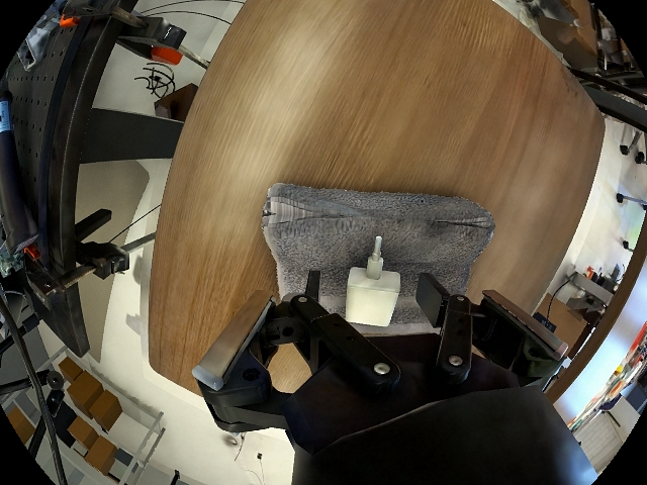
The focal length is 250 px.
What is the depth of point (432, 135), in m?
0.185
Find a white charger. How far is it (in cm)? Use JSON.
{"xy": [378, 290], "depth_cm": 16.6}
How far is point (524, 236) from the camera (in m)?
0.206
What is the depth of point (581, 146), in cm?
16.8
